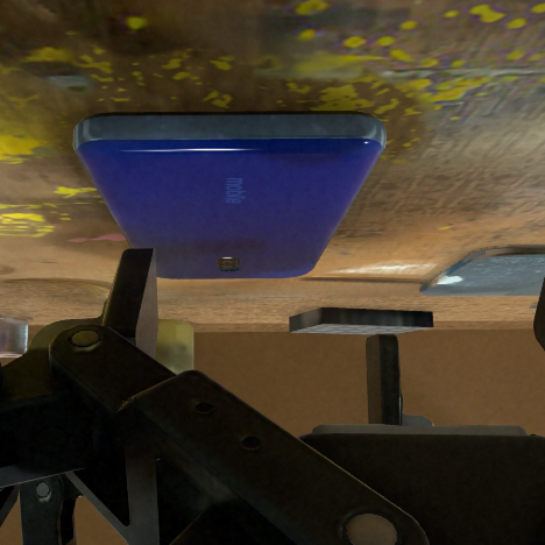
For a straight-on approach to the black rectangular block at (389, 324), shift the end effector 8.8 cm right and 18.1 cm down.
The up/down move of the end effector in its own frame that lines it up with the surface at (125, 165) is 1.8 cm up.
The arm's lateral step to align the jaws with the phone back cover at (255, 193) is 1.9 cm left.
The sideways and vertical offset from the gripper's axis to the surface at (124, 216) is 6.2 cm left and 1.1 cm down.
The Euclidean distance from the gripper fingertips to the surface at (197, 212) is 6.6 cm.
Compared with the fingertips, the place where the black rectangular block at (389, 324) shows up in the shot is lower.
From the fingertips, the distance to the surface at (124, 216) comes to 8.5 cm.
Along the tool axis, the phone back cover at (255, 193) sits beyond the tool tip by 3.9 cm.
